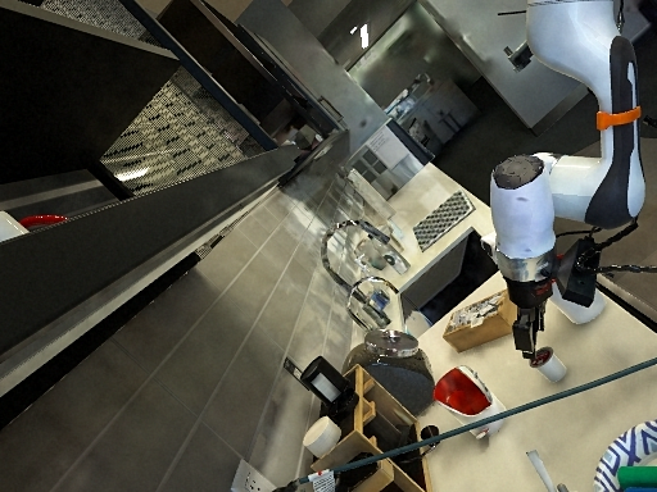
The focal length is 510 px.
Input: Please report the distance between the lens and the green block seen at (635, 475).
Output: About 62.4 centimetres.
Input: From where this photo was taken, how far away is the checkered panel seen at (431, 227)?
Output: About 224.5 centimetres.
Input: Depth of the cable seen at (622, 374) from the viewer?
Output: About 75.2 centimetres.
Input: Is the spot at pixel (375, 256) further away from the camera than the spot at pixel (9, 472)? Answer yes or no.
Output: Yes.
